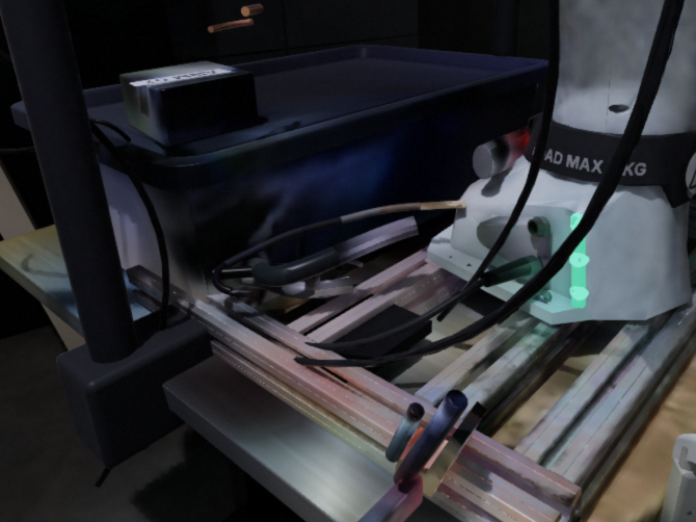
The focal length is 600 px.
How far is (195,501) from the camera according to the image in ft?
4.507

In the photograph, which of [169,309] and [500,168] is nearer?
[500,168]

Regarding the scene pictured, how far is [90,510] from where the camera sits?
137.2 centimetres

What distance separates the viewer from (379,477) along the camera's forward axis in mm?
388

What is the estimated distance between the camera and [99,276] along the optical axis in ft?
1.415

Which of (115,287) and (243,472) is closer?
(115,287)

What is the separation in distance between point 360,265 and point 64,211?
8.72 inches

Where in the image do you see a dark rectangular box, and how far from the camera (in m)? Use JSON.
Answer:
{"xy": [169, 121], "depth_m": 0.522}

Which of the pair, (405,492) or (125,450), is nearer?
(405,492)

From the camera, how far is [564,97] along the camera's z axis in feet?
1.411

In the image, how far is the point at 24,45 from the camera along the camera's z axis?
35.6 centimetres

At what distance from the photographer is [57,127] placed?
0.380m

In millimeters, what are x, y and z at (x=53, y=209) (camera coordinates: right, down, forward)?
(-199, -36, 409)

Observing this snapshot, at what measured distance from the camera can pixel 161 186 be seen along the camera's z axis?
0.458m

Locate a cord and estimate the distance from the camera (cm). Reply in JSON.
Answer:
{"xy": [366, 214], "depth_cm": 54.5}

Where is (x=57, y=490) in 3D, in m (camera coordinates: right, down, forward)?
(-0.657, 0.514, 1.427)

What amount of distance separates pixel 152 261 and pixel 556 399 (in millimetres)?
378

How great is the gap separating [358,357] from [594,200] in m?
0.282

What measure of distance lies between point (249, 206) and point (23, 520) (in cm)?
120.3
